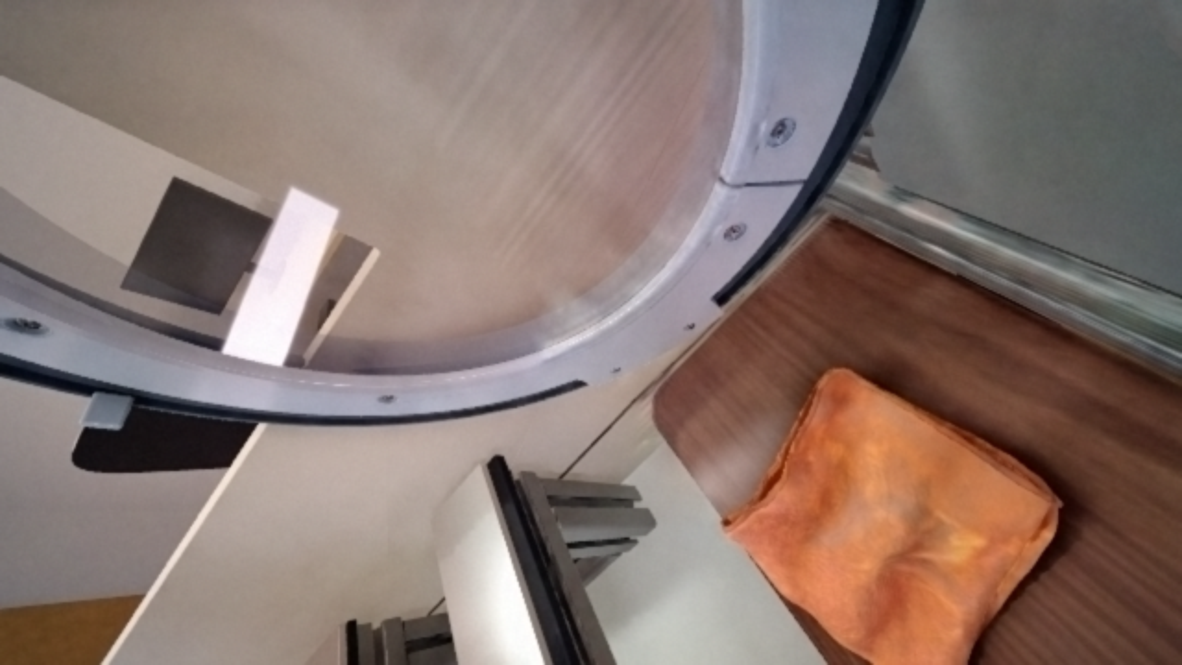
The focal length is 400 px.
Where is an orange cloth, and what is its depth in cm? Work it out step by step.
Pixel: (905, 531)
Edges: (822, 625), (957, 427)
Size in pixels = sqrt((957 - 822)^2 + (625 - 427)^2) = 240 px
True size: about 10.1 cm
Depth = focal length * true size / size in pixels = 400 * 10.1 / 240 = 16.8 cm
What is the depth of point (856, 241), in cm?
23.0
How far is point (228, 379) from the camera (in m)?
0.131
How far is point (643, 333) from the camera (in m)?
0.162
